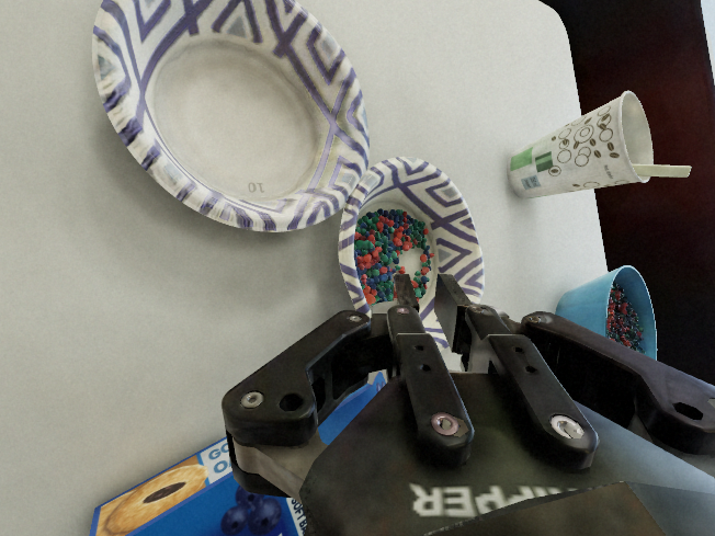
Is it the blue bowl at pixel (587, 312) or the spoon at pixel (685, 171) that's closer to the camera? spoon
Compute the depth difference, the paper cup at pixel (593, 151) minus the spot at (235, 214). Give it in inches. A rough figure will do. 6
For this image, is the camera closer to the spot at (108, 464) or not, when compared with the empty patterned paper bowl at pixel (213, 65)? yes
